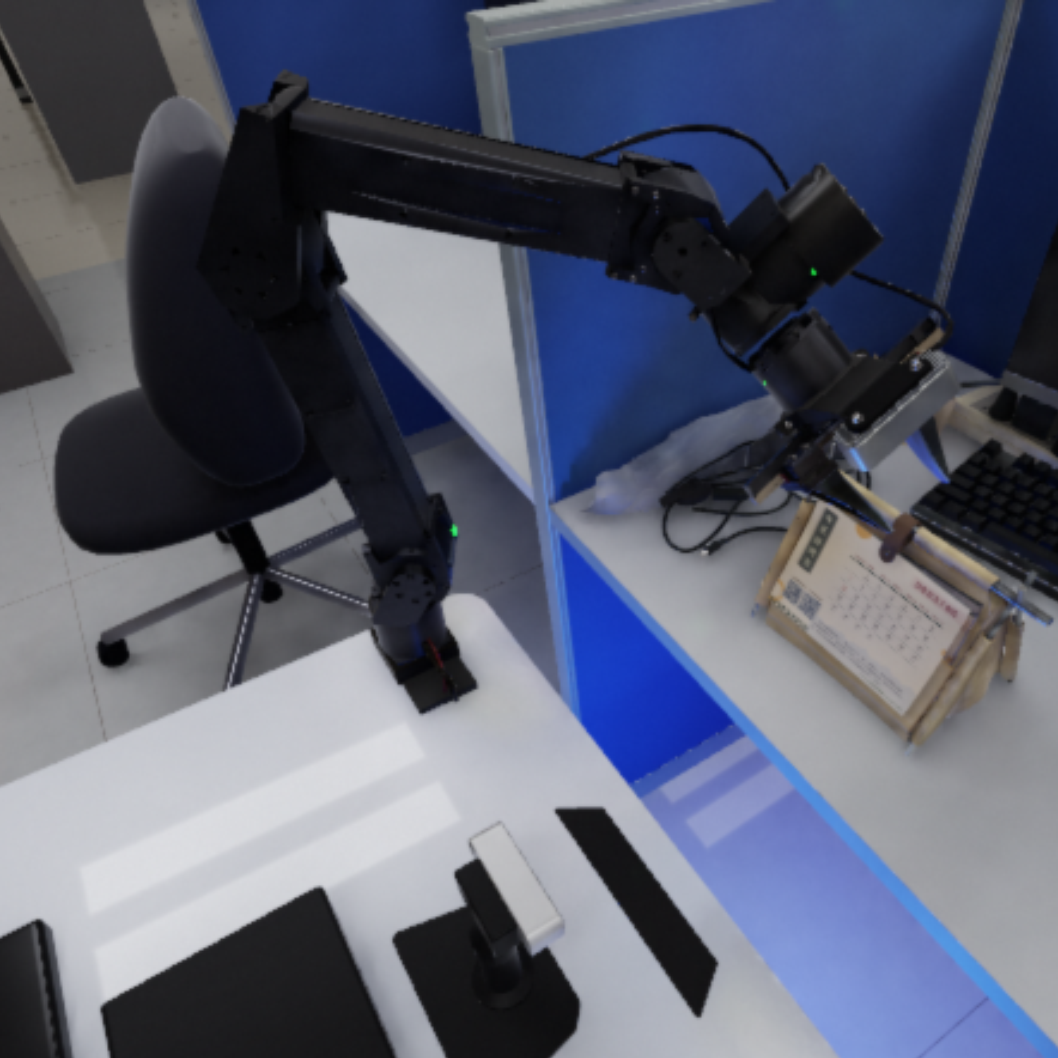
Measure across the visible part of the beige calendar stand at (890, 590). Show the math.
True size ≈ 20.9 cm
Edges: (799, 509), (990, 680)
Size in the image = √((990 − 799)² + (680 − 509)²) = 256 px
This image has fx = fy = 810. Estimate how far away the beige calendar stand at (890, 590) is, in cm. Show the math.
Distance from the camera = focal length × true size / size in the image = 810 × 20.9 / 256 = 66.1 cm
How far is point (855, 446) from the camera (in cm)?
46.9
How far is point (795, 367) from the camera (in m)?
0.53
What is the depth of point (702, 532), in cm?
86.6
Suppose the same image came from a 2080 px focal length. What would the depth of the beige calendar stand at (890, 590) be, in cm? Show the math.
Distance from the camera = focal length × true size / size in the image = 2080 × 20.9 / 256 = 169.8 cm
